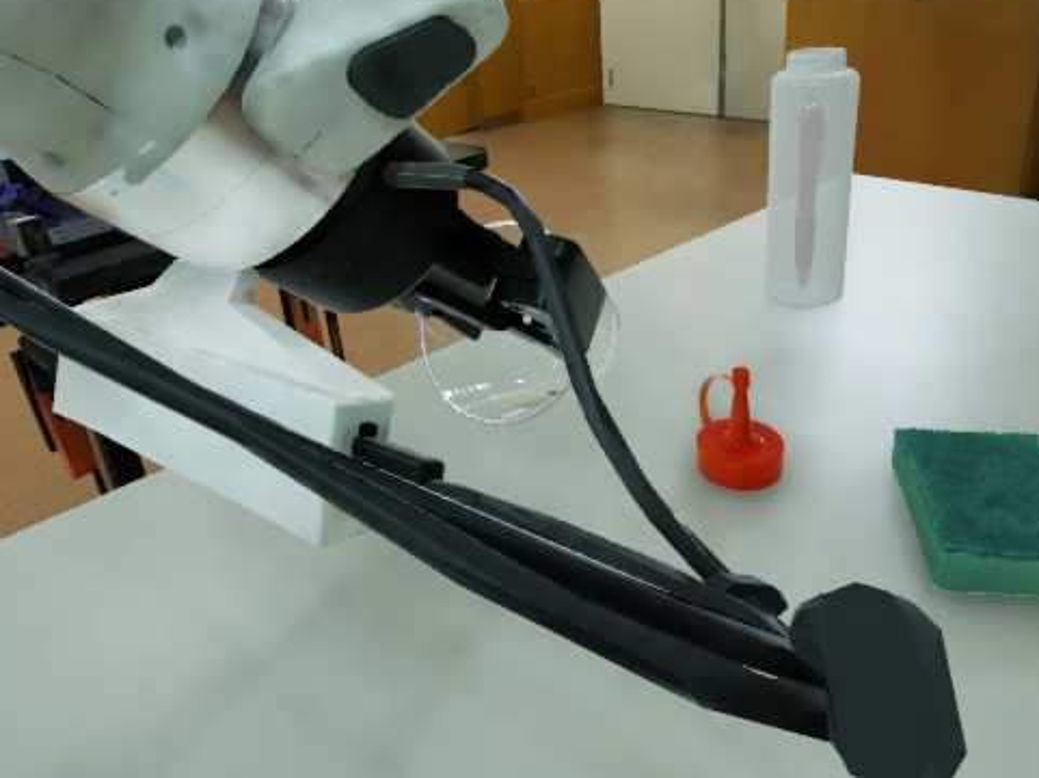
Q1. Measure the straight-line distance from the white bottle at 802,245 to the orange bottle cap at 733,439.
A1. Around 194 mm.

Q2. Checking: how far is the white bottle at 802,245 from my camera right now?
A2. Around 508 mm.

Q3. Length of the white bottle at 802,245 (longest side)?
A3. Around 169 mm.

